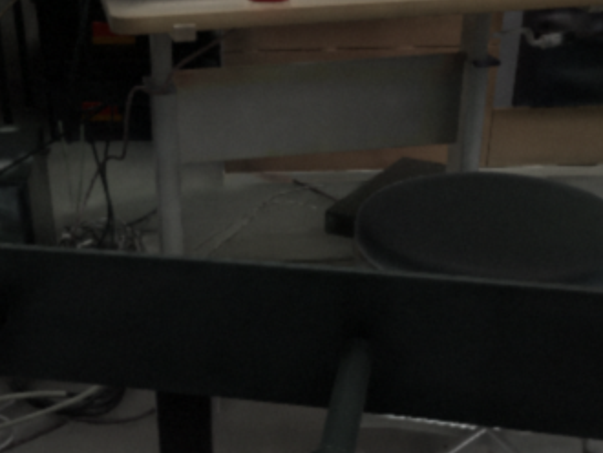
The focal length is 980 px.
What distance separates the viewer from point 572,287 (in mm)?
151

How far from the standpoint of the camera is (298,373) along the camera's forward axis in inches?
6.37

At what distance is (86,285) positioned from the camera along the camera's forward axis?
163 mm

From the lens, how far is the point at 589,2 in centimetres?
144.5

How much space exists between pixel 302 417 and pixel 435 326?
4.672 feet

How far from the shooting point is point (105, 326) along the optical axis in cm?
16.5

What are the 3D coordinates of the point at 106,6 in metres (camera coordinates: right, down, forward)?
(-0.268, -0.301, 1.357)

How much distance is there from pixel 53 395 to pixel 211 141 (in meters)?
0.544

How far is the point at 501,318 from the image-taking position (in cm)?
15.3

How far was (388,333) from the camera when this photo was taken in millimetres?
157

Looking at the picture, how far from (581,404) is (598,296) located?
0.018 metres

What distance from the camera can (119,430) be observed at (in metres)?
1.503

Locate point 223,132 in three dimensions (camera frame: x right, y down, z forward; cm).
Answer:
(-14.0, -16.7, 176.7)

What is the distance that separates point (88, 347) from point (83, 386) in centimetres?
150.7

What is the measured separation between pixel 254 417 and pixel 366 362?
4.678 feet

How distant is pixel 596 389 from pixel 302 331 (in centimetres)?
4.6

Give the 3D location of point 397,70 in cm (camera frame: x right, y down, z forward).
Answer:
(16.9, -27.8, 181.3)

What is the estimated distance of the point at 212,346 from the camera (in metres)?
0.163
